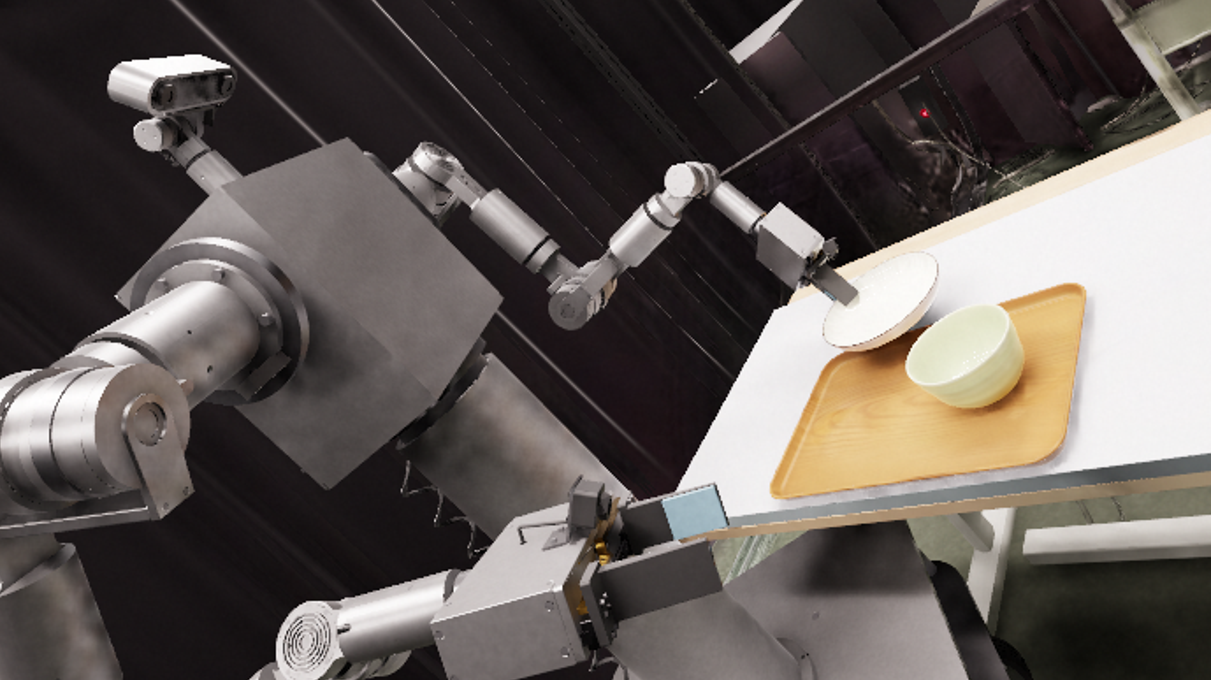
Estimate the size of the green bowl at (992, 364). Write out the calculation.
Actual span ≈ 11.0 cm
Edge pixels: (919, 384), (1017, 335)
Span in pixels = √((1017 − 919)² + (384 − 335)²) = 110 px
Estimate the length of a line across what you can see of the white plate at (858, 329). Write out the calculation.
Actual span ≈ 17.7 cm
Edge pixels: (838, 348), (932, 255)
Span in pixels = √((932 − 838)² + (348 − 255)²) = 132 px
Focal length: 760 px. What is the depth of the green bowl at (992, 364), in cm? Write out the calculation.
Depth = focal length × actual span / span in pixels = 760 × 11.0 / 110 = 76.0 cm
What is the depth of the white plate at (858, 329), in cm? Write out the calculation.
Depth = focal length × actual span / span in pixels = 760 × 17.7 / 132 = 101.9 cm
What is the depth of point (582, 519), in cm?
48.4
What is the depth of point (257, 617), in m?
1.628
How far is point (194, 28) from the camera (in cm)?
185.0
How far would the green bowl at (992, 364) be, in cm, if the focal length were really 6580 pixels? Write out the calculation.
Depth = focal length × actual span / span in pixels = 6580 × 11.0 / 110 = 658.0 cm
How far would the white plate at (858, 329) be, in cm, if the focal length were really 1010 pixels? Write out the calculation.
Depth = focal length × actual span / span in pixels = 1010 × 17.7 / 132 = 135.4 cm
